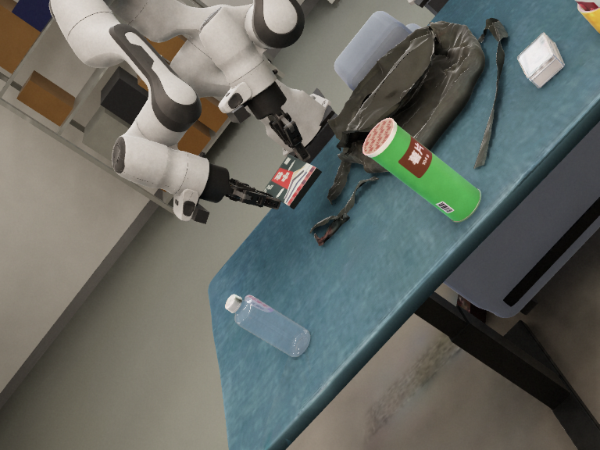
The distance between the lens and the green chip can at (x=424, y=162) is 1.24 m.
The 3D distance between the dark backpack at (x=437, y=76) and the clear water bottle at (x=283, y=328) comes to 0.59 m.
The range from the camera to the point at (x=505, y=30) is 1.51 m.
